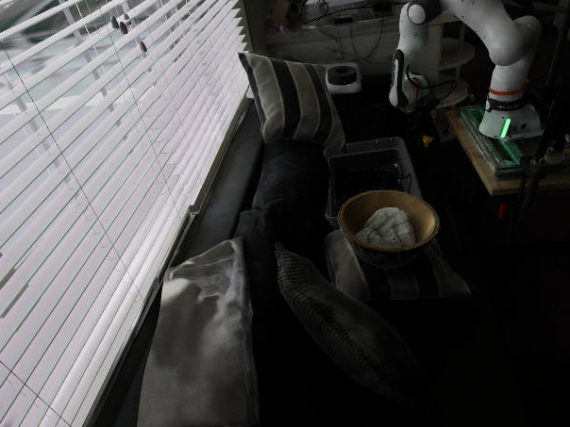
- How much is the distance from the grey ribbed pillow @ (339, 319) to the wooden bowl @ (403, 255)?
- 33.5 cm.
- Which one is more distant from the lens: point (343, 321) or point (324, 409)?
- Point (324, 409).
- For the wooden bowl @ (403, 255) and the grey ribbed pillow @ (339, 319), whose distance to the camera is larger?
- The wooden bowl.
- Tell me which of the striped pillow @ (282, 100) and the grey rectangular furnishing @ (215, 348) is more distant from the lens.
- The striped pillow.
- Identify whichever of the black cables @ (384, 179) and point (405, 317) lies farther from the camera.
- The black cables @ (384, 179).
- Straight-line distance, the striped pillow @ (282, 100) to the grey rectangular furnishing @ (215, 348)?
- 108.0 cm.
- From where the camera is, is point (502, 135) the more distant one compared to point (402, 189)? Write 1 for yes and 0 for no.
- 0
